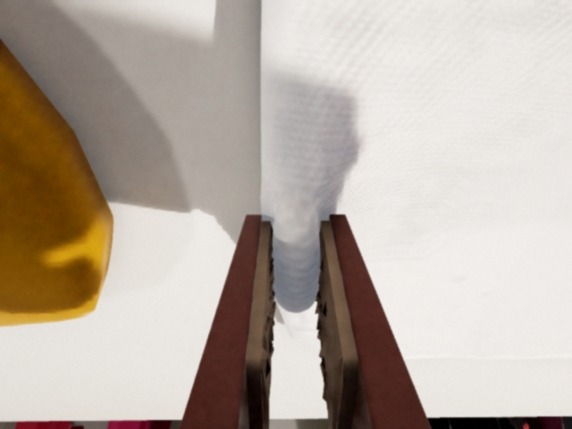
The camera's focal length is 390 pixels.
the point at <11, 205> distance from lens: 8.7 cm.
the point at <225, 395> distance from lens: 4.6 cm.
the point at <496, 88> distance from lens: 8.0 cm.
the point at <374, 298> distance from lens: 6.1 cm.
